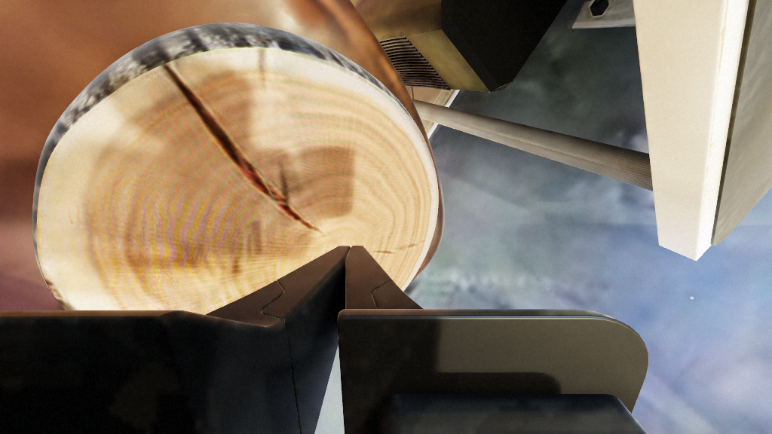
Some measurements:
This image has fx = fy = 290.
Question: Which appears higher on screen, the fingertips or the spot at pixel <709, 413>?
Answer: The fingertips are higher in the picture.

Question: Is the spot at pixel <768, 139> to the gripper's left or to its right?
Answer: The answer is right.

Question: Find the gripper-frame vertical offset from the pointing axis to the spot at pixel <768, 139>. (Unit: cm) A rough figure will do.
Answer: The TCP, moving up or down in the end effector's frame to center on the spot at pixel <768, 139>, needs to go 3 centimeters up.

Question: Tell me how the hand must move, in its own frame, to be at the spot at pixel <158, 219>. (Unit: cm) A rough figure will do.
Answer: Go 16 centimeters left, 3 centimeters down and 12 centimeters forward.

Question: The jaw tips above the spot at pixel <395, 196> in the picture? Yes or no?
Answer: No.

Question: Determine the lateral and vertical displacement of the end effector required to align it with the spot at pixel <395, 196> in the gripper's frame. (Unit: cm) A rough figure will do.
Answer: To center the spot at pixel <395, 196> on the tool axis, the gripper moves 2 centimeters right and 3 centimeters down.

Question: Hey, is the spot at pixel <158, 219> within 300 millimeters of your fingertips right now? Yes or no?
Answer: yes

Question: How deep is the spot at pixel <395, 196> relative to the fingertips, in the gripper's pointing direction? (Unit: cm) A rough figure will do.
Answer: Close to 21 centimeters.

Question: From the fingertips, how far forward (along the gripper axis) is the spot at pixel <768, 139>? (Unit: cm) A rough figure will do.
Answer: I'd say 15 centimeters.

